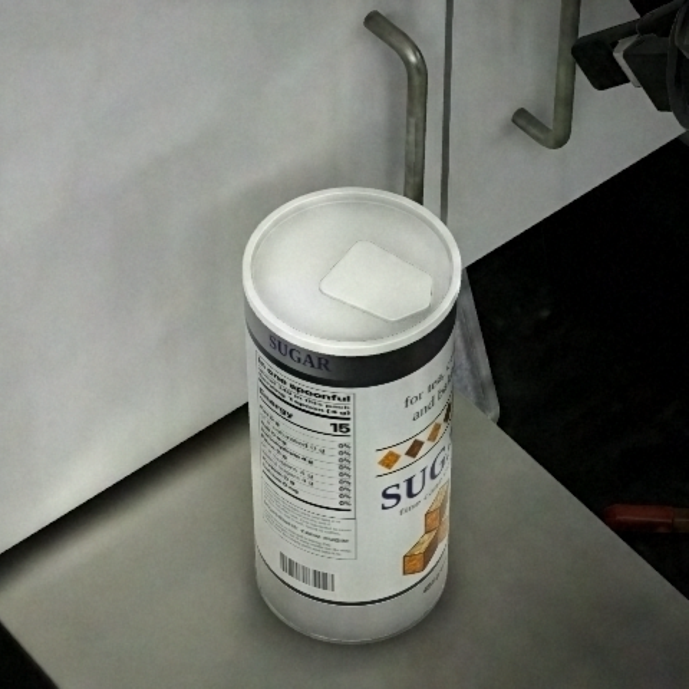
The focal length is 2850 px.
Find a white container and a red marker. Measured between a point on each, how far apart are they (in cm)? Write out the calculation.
White container: pixel (320, 277), depth ≈ 101.4 cm
Red marker: pixel (646, 514), depth ≈ 170.5 cm
Gap across the image ≈ 25.0 cm
Depth gap = 170.5 − 101.4 = 69.1 cm
Distance = √(gap across the image² + depth gap²) = √(25.0² + 69.1²) = 73.5 cm
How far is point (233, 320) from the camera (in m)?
1.15
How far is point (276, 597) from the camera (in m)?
1.12
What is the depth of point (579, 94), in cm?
121.7
